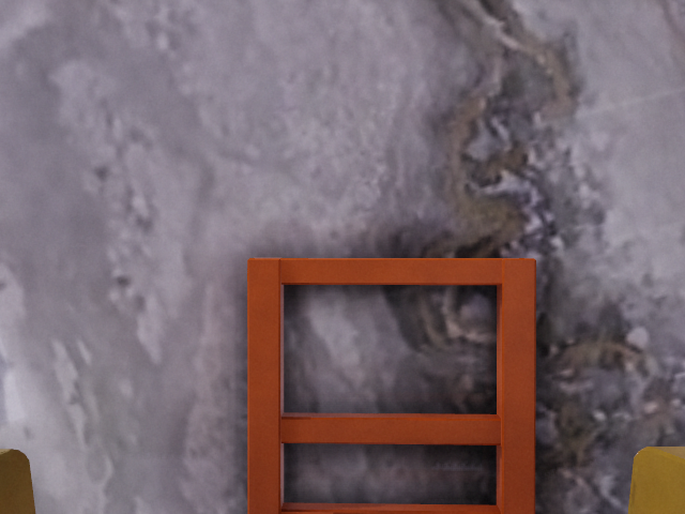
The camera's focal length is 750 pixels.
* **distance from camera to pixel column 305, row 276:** 11.3 centimeters
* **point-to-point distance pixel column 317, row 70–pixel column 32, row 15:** 4.4 centimeters
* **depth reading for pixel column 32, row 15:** 11.4 centimeters
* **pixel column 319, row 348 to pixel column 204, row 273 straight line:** 2.2 centimeters
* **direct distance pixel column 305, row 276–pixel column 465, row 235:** 2.6 centimeters
